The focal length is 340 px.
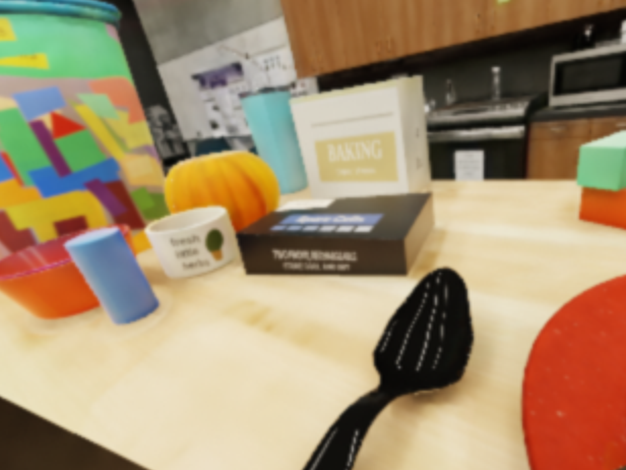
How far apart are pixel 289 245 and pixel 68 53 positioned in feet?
1.21

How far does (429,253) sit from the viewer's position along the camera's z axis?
307 mm

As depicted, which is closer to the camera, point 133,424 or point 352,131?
point 133,424

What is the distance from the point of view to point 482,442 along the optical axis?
0.13 m

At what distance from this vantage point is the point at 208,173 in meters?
0.44

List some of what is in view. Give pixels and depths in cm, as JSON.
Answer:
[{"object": "white round container", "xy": [171, 241], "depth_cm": 37.0}, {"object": "white baking box", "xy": [379, 127], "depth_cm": 44.3}, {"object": "black spoon", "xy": [444, 336], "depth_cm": 17.8}, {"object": "blue cylinder block", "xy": [127, 302], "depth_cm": 31.9}, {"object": "black box", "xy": [291, 230], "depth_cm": 32.4}]

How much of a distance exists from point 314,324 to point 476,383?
123mm

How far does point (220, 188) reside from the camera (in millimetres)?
435

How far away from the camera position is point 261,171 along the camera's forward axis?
465 millimetres

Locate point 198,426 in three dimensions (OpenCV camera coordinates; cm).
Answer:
(-5.8, 10.4, 19.0)

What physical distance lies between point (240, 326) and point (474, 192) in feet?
1.16

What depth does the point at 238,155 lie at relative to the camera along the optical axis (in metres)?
0.47

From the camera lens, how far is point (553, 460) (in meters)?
0.09

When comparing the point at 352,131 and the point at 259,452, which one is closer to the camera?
the point at 259,452

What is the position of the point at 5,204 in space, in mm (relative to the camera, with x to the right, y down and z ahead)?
(-338, -29, 467)

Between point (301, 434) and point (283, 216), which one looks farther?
point (283, 216)

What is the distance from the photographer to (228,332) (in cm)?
26.9

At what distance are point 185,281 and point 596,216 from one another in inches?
16.34
